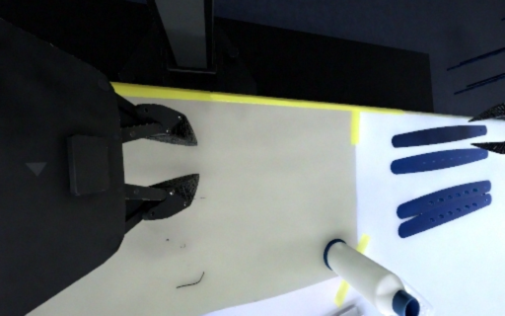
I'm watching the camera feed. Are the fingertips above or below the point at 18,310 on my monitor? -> Above
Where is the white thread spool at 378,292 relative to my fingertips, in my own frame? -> Right 9.3 inches, then down 6.7 inches, then forward 0.4 inches
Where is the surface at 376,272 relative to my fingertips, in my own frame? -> Right 9.7 inches, then down 6.1 inches, then forward 1.0 inches
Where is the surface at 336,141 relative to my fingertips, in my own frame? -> Right 9.2 inches, then up 1.3 inches, then forward 4.5 inches
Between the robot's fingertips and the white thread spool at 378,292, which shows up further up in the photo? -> The robot's fingertips
